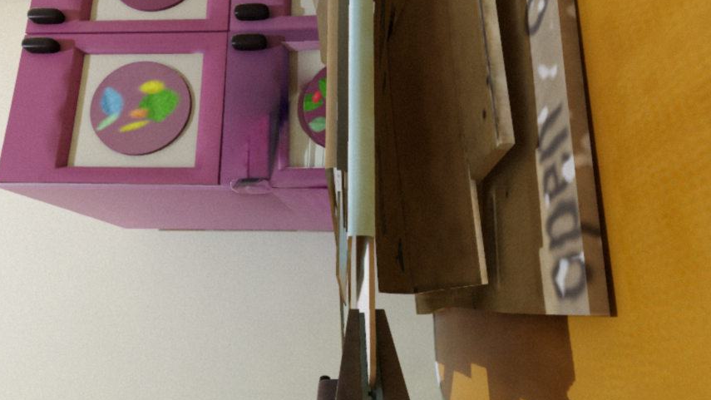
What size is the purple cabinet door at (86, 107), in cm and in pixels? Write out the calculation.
Real size ≈ 53.3 cm
Edge pixels: (10, 106), (224, 109)
Size in the image = √((224 − 10)² + (109 − 106)²) = 214 px
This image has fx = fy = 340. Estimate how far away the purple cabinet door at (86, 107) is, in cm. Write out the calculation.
Depth = focal length × real size ÷ size in the image = 340 × 53.3 ÷ 214 = 84.7 cm
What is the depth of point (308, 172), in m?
0.77
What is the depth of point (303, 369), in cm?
116.8
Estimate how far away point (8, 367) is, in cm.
121.1
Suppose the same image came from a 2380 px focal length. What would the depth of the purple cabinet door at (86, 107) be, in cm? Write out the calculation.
Depth = focal length × real size ÷ size in the image = 2380 × 53.3 ÷ 214 = 592.8 cm
